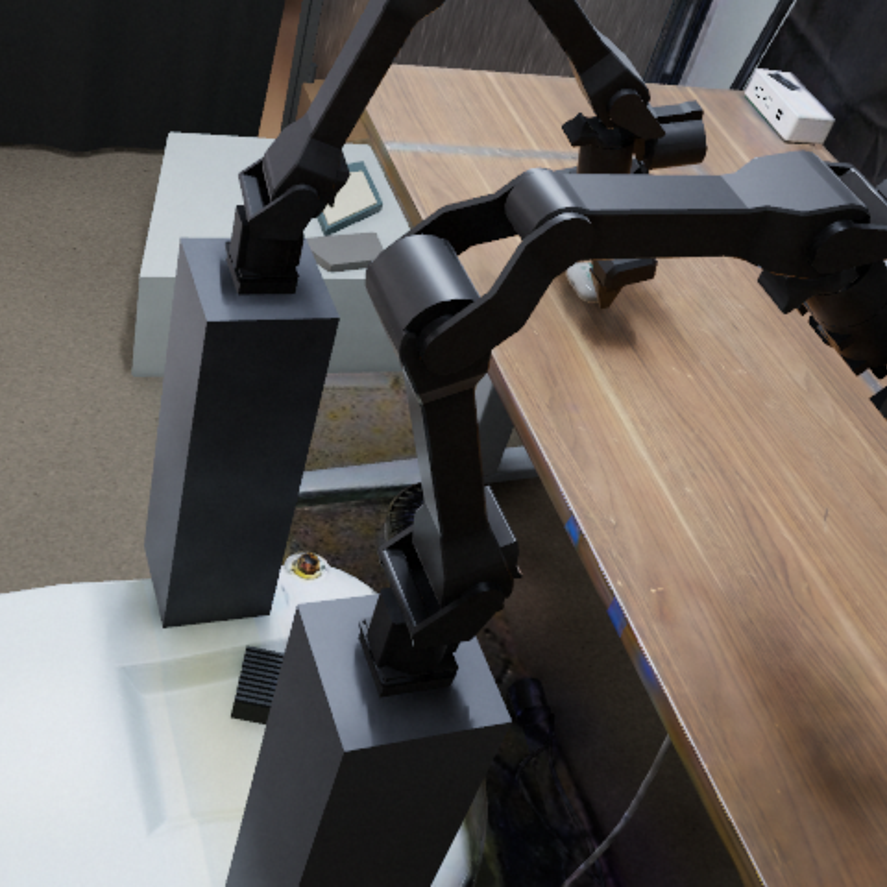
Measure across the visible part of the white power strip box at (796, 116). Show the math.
Actual size ≈ 15.9 cm
Edge pixels: (754, 70), (820, 143)
Apparent size = √((820 − 754)² + (143 − 70)²) = 98 px
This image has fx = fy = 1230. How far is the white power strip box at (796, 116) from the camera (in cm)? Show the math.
Depth = focal length × actual size ÷ apparent size = 1230 × 15.9 ÷ 98 = 199.6 cm
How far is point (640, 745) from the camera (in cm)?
207.4
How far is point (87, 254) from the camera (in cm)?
264.8
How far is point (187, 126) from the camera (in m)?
2.947
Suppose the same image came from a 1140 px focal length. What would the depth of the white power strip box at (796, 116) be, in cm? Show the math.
Depth = focal length × actual size ÷ apparent size = 1140 × 15.9 ÷ 98 = 185.0 cm
